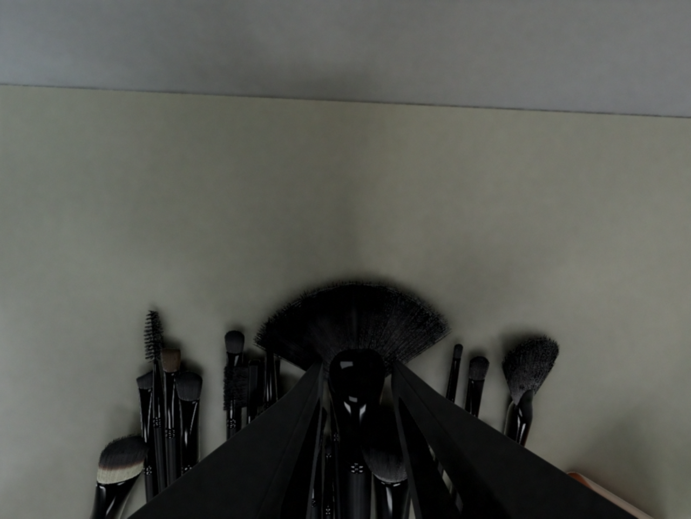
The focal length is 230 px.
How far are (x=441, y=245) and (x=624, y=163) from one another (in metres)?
0.082

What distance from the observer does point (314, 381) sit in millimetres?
80

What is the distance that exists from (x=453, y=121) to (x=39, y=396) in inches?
9.36

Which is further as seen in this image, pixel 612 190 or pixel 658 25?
pixel 612 190

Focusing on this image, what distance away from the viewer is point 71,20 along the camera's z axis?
59 mm

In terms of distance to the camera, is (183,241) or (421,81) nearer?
(421,81)

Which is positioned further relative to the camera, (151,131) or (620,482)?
(620,482)

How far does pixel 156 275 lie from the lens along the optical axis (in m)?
0.106

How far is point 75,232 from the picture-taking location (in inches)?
4.04

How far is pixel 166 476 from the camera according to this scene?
122 millimetres

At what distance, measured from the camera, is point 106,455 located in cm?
10.8

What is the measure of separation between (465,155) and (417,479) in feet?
0.391

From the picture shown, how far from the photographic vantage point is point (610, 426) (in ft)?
0.398

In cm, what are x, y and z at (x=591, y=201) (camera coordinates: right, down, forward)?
(10.6, -2.5, 10.0)

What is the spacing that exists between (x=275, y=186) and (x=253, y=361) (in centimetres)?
8.1

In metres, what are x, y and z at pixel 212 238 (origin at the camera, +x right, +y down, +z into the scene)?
(-0.059, -0.009, 0.103)

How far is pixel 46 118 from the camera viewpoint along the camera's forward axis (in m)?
0.094
